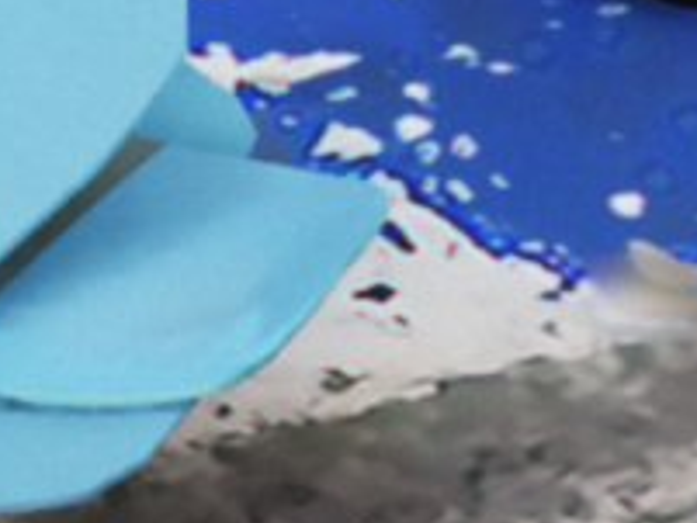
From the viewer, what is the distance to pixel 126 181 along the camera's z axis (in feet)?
3.167

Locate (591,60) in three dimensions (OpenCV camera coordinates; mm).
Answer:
(60, -50, 1102)

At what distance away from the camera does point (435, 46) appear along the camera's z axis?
109.4 cm

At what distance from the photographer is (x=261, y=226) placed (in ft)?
3.034

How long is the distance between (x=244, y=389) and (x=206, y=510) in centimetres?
4.0

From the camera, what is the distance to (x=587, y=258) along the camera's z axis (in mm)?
1047

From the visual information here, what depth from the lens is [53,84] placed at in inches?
36.52

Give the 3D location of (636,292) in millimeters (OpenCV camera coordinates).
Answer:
(68, 7, 1042)

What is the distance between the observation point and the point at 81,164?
920mm

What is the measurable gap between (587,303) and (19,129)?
6.67 inches

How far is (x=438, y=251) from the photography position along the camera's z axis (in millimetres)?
1038

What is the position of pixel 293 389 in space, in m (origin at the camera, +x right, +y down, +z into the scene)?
(-0.012, 0.029, 0.994)

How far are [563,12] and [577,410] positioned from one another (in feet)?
0.472

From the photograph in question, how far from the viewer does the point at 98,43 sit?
92.6 cm

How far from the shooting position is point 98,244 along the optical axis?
0.945m
